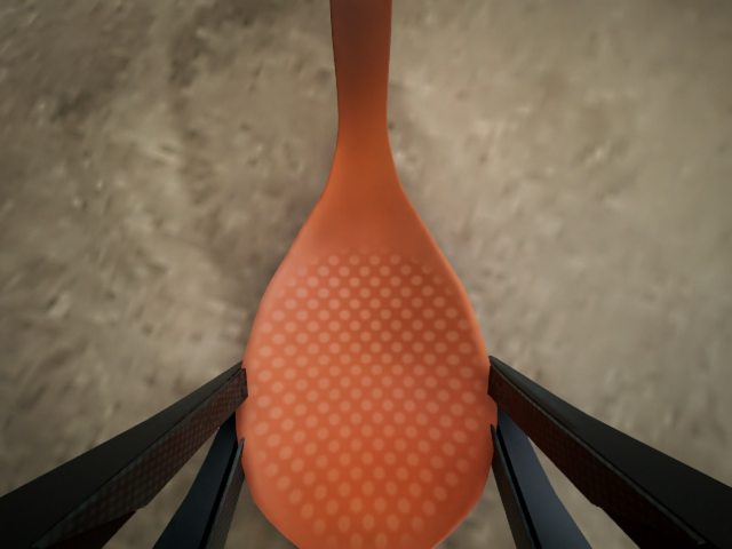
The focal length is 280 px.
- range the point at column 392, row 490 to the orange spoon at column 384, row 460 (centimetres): 0.8
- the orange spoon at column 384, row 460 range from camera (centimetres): 8.7
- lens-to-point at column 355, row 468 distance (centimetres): 8.6
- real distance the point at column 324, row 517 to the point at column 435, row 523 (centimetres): 3.2
